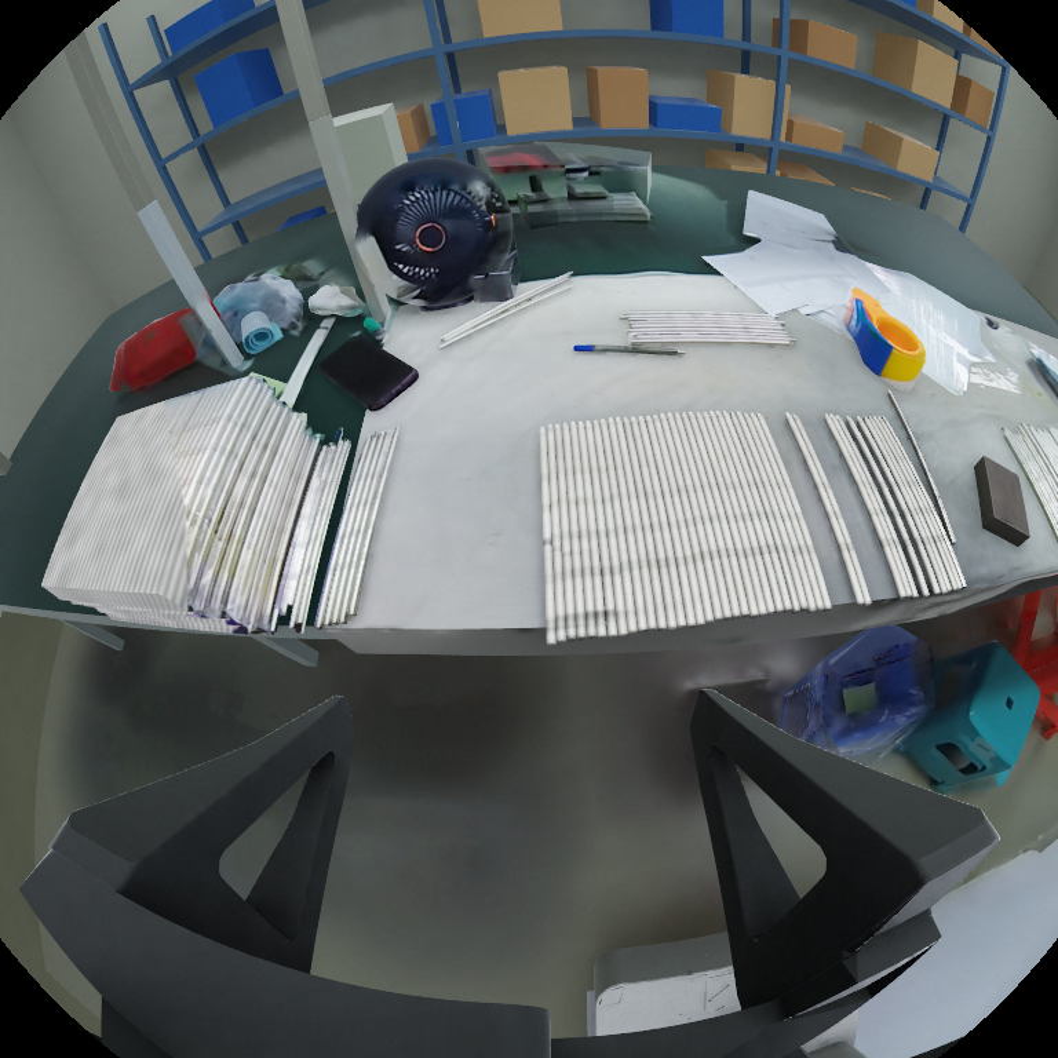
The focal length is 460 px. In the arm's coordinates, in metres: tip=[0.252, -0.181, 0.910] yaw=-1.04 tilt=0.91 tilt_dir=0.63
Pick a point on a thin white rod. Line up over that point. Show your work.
Thin white rod: pixel (575, 544)
Spot straight below the gripper: (577, 769)
Offset right in the picture ≈ 0.014 m
Offset up in the picture ≈ 0.175 m
Picture right, in the arm's axes = (cos(yaw), sin(yaw)) = (cos(-1.04), sin(-1.04)) = (0.506, -0.862)
Picture up, in the arm's axes = (-sin(yaw), cos(yaw)) = (0.862, 0.506)
Move = offset right × picture right + offset up × picture up = 0.014 × (0.506, -0.862) + 0.175 × (0.862, 0.506) = (0.158, 0.076) m
New position = tip + move = (0.252, -0.181) + (0.158, 0.076) = (0.410, -0.105) m
Distance to move = √(0.158² + 0.076²) = 0.175 m
Already lined up (within 0.02 m)? 0.175 ≥ 0.02, so no
